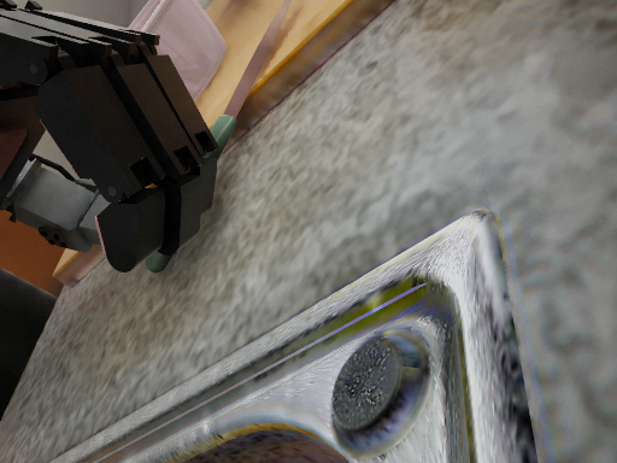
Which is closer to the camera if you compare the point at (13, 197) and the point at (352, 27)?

the point at (352, 27)

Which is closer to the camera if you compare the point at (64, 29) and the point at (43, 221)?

the point at (64, 29)

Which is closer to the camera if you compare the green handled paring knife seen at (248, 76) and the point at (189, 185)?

the point at (189, 185)

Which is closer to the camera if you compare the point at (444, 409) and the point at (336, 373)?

the point at (444, 409)

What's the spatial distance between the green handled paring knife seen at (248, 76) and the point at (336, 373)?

approx. 9.2 inches

